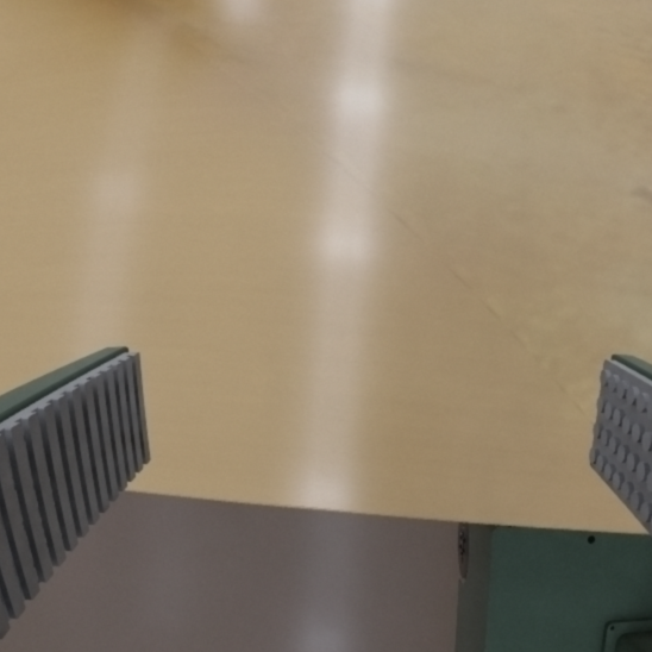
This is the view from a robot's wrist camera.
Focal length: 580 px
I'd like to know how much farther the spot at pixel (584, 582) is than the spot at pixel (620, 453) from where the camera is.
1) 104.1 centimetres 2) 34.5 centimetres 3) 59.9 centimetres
3
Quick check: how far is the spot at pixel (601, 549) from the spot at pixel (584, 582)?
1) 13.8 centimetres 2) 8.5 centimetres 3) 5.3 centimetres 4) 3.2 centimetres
3
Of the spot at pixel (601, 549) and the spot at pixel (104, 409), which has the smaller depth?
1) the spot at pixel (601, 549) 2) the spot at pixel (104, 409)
2
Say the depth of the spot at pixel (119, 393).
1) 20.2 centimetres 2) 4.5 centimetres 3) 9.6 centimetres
3
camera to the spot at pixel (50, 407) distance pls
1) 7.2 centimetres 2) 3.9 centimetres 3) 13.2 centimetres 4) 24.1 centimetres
1
